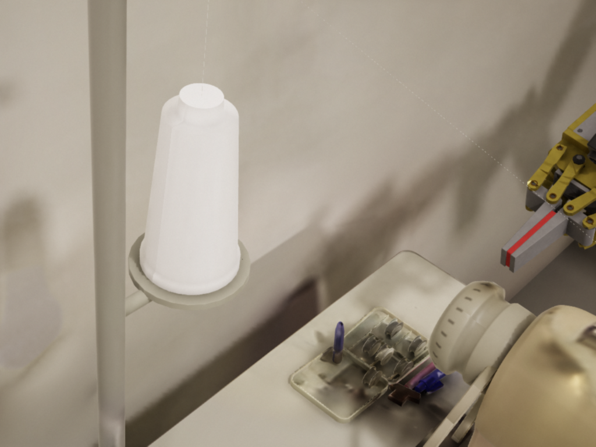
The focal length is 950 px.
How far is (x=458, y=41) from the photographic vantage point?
123.7cm

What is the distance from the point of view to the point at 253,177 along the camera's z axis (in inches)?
40.04

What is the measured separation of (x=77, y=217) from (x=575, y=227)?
0.421 meters

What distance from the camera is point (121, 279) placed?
20.76 inches

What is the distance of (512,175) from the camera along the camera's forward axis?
5.635 feet

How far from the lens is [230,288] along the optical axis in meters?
0.577

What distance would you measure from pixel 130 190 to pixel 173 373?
1.067ft

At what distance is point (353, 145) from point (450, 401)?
1.203 ft

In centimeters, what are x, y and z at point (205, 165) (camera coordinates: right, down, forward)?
(-5.0, -3.1, 51.5)

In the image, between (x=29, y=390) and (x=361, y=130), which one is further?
(x=361, y=130)

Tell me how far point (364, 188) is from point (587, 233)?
0.504 meters

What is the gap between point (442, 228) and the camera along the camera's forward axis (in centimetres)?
157.6

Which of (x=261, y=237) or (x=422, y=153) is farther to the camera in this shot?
(x=422, y=153)

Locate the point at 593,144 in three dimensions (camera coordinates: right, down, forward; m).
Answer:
(0.240, -0.065, 0.774)

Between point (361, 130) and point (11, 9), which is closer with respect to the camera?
point (11, 9)

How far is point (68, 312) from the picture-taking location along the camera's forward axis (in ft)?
2.910

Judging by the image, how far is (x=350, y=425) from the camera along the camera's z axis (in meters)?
0.888

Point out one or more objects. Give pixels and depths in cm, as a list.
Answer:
- white cone (205, 191): 52.5 cm
- grey thread stand pole (114, 104): 44.6 cm
